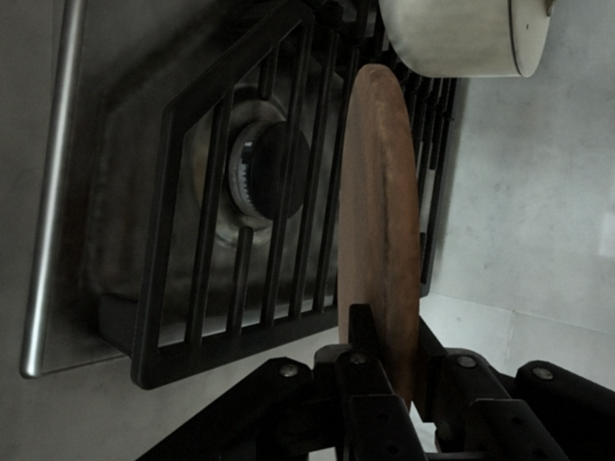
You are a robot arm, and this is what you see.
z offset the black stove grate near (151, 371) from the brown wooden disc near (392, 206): 10.5 cm
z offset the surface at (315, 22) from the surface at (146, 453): 24.3 cm
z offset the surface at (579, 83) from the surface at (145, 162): 29.1 cm
